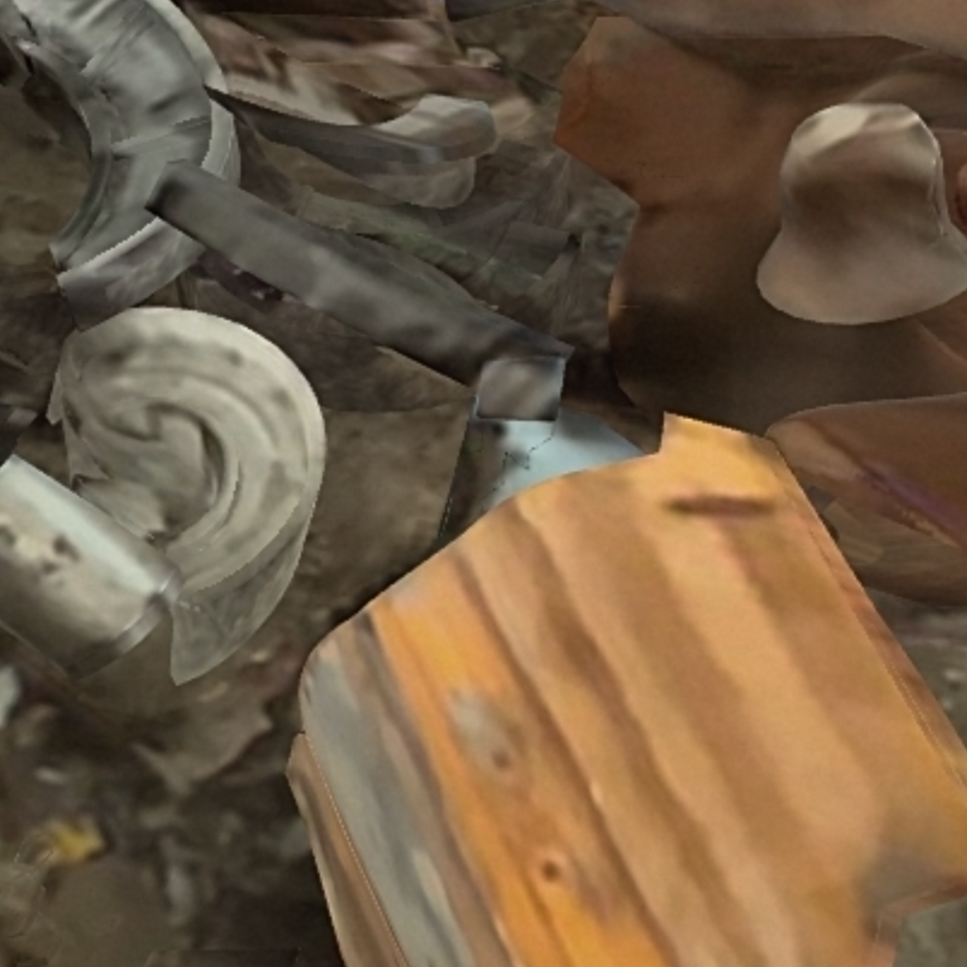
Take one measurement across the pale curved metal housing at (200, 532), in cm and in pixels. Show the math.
Actual size ≈ 7.8 cm
Edge pixels: (65, 438), (285, 591)
Size in the image = √((285 - 65)² + (591 - 438)²) = 268 px
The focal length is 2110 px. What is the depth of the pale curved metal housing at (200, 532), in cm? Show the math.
Depth = focal length × actual size / size in the image = 2110 × 7.8 / 268 = 61.4 cm
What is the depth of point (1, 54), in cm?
69.7
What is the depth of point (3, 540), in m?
0.55
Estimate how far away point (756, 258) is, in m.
0.61
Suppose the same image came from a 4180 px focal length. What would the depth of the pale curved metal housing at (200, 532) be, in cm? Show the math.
Depth = focal length × actual size / size in the image = 4180 × 7.8 / 268 = 121.7 cm
